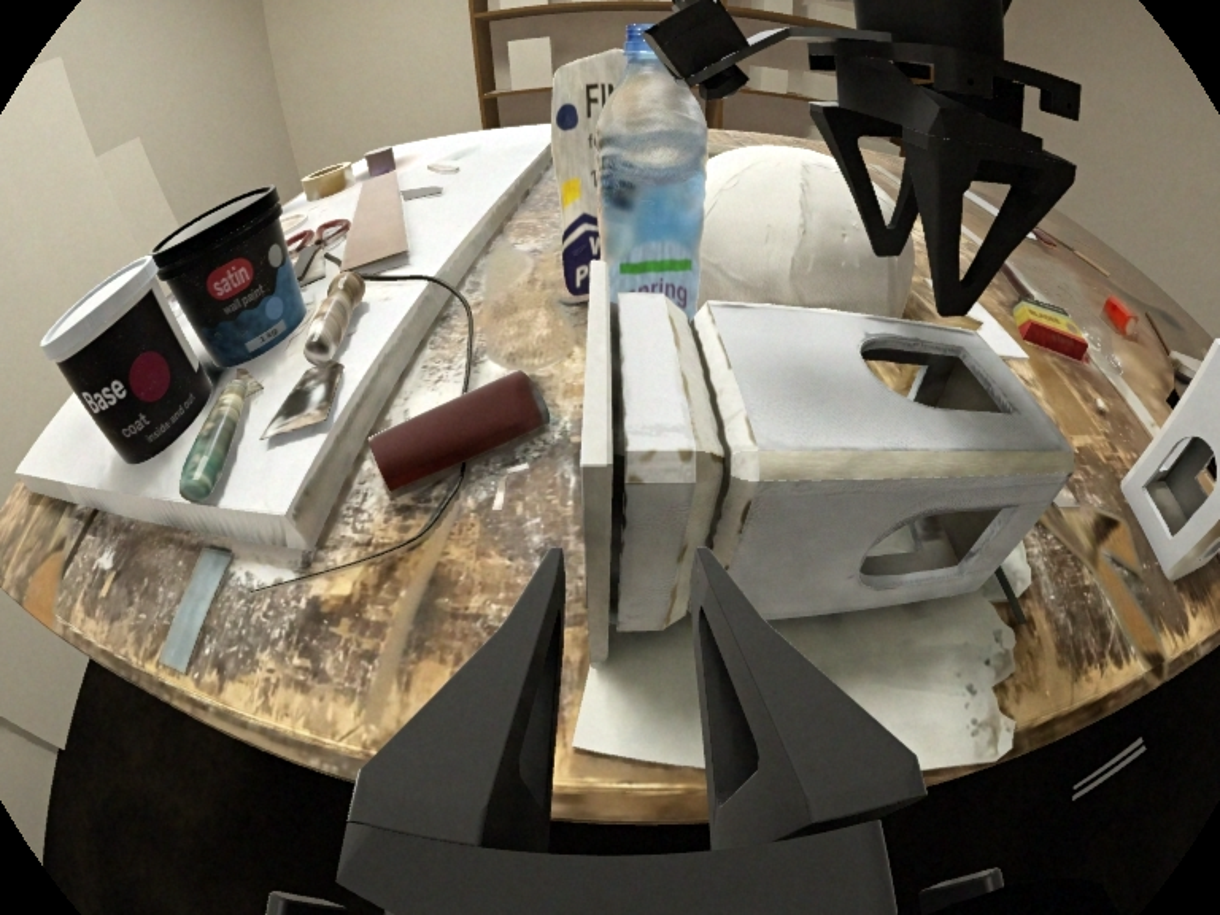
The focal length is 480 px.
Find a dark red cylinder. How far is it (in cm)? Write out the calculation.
Position in the image: (423, 436)
Edge pixels: (378, 466), (540, 393)
Size in pixels = sqrt((540 - 378)^2 + (466 - 393)^2) = 178 px
Real size ≈ 10.4 cm
Depth = focal length * real size / size in pixels = 480 * 10.4 / 178 = 28.0 cm
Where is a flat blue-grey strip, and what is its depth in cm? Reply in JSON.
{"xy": [199, 606], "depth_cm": 20.6}
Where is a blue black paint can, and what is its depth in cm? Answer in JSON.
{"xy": [229, 310], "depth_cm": 28.2}
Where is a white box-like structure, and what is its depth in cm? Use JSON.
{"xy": [785, 436], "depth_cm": 13.7}
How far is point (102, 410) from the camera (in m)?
0.203
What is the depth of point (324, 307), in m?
0.307
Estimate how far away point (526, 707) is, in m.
0.071
